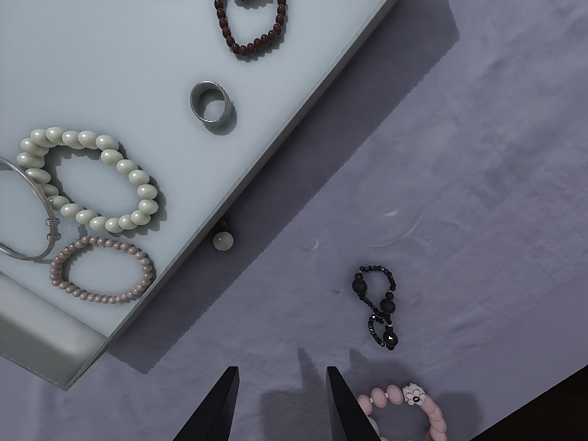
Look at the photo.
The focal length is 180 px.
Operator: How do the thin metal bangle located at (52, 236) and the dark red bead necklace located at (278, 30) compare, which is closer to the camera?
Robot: That's the dark red bead necklace.
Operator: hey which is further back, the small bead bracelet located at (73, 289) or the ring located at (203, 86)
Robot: The small bead bracelet is further.
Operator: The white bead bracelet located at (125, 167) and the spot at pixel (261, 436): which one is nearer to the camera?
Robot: That's the white bead bracelet located at (125, 167).
